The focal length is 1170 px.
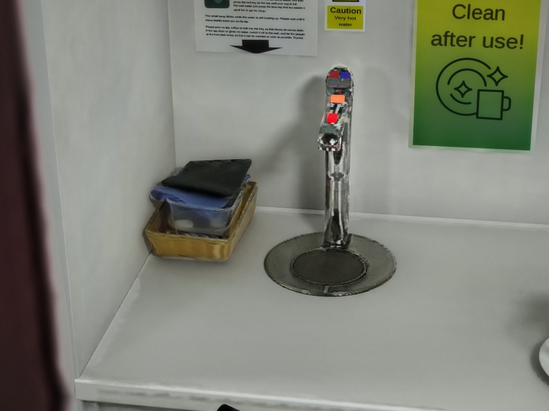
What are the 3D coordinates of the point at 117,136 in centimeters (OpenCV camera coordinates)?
(-23.4, -10.4, 174.3)

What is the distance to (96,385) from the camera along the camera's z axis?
5.335 ft

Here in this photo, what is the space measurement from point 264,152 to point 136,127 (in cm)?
30.5

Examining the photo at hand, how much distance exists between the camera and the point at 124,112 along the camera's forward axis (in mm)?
1772

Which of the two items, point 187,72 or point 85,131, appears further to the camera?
point 187,72

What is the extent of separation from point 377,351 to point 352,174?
0.459 metres

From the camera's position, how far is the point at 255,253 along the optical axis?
6.434 feet

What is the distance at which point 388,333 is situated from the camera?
1730 millimetres

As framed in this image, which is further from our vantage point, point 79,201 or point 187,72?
point 187,72

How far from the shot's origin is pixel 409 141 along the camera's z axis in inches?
79.18

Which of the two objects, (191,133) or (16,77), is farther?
(191,133)

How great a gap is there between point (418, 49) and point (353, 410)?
0.664 meters

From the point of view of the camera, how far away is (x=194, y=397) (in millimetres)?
1606

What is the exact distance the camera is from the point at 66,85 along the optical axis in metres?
1.506

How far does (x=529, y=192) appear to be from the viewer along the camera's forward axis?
2015 millimetres

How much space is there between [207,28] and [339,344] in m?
0.615

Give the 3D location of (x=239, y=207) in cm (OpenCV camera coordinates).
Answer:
(-6.0, 0.4, 197.8)
